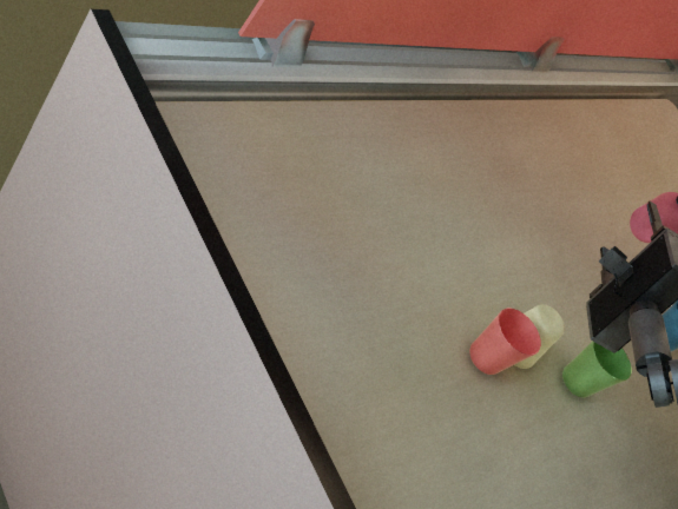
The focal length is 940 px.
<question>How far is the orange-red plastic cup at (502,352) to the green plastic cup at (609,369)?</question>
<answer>0.8 feet</answer>
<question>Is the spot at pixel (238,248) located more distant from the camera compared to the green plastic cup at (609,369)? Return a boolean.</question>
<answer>false</answer>
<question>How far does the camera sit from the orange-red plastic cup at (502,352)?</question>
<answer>4.3 feet</answer>
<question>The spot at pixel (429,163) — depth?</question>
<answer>5.2 feet</answer>
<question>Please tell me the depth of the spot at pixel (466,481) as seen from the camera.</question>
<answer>4.0 feet</answer>
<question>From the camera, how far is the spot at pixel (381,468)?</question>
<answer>3.8 feet</answer>
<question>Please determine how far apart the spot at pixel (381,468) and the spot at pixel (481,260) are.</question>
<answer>1.5 feet</answer>
